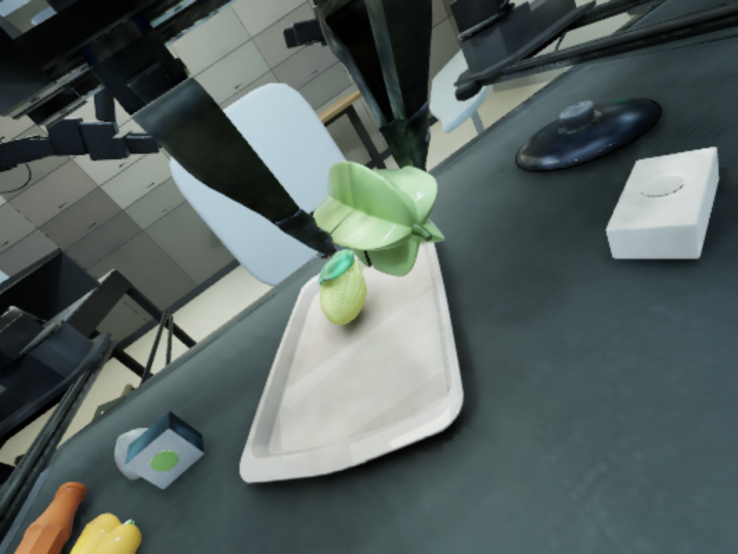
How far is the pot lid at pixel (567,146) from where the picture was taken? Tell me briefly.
About 12.3 inches.
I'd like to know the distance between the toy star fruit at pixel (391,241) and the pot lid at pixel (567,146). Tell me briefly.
It comes to 10.3 inches.
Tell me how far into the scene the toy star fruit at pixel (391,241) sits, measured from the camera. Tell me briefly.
The camera is 5.3 inches from the toy star fruit at pixel (391,241).
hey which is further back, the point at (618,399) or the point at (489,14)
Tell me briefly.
the point at (489,14)
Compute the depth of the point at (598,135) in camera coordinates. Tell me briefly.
Its depth is about 11.8 inches.
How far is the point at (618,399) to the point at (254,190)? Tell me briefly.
It comes to 6.6 inches.
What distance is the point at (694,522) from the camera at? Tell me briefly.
It's about 4.5 inches away.
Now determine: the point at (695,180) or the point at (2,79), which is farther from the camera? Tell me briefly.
The point at (695,180) is more distant.
